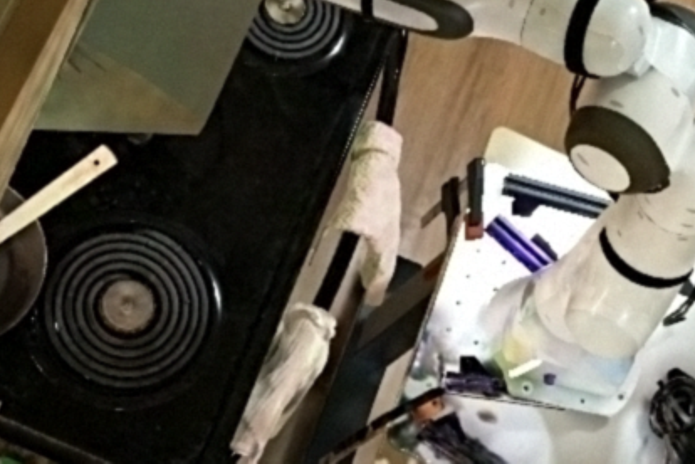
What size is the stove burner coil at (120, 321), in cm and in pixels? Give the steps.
Actual span ~ 19.1 cm
Opposite edges: (95, 381), (158, 232)
Span in the image = sqrt((158 - 95)**2 + (381 - 232)**2) = 162 px
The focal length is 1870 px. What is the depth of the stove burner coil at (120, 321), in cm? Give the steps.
Depth = focal length * actual span / span in the image = 1870 * 19.1 / 162 = 220.5 cm
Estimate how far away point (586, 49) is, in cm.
185.4
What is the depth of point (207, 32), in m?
1.479
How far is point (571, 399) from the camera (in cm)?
245.1
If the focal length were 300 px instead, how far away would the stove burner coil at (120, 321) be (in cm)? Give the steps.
Depth = focal length * actual span / span in the image = 300 * 19.1 / 162 = 35.4 cm
